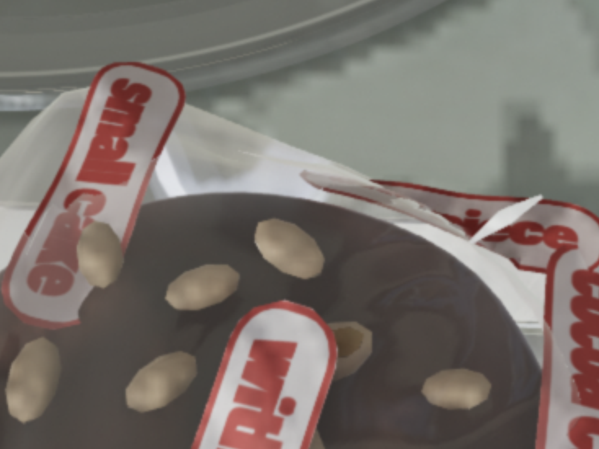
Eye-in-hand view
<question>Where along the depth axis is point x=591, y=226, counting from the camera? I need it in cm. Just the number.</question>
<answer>8.9</answer>
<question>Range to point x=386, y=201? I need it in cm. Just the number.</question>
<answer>8.7</answer>
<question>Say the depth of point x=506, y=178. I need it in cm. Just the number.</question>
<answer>16.3</answer>
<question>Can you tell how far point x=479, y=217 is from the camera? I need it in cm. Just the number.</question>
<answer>9.2</answer>
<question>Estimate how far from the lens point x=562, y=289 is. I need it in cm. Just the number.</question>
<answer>8.4</answer>
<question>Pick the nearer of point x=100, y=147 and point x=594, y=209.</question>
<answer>point x=100, y=147</answer>
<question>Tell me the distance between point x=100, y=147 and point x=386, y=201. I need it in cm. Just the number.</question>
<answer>2.8</answer>
